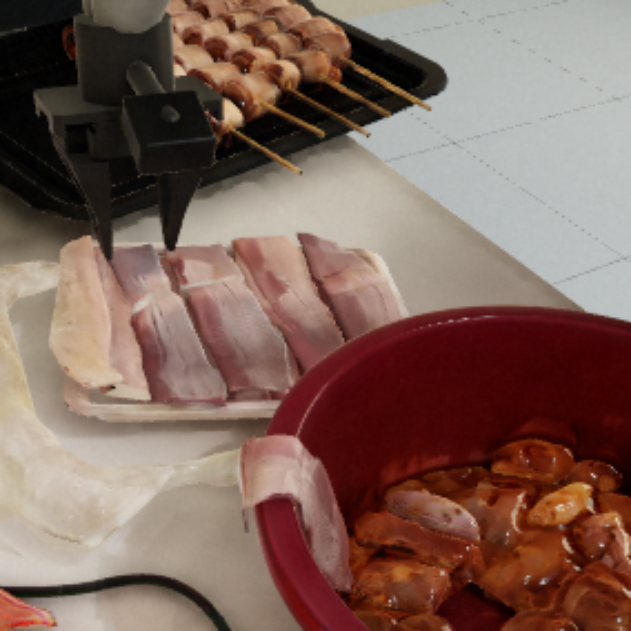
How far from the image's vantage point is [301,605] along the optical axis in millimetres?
458

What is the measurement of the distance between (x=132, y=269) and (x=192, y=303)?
0.165 feet

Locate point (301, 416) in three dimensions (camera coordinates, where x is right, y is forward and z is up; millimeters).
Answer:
(-7, 543, -47)

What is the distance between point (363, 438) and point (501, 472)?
8.5 centimetres

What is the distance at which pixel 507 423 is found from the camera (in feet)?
2.132

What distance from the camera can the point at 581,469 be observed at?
2.110ft

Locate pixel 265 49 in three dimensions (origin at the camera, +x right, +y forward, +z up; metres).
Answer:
(-0.043, 1.025, 0.226)

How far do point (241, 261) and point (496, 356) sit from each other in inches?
8.31

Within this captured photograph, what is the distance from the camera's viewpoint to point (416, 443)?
63.6cm

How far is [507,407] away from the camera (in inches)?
25.47

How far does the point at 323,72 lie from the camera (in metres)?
1.023

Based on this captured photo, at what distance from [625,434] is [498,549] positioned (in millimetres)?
99

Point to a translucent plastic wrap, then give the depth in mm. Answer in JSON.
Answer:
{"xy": [63, 487], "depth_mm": 593}

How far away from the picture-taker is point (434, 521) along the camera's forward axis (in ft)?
1.988

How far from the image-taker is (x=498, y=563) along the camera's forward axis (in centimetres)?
59.9
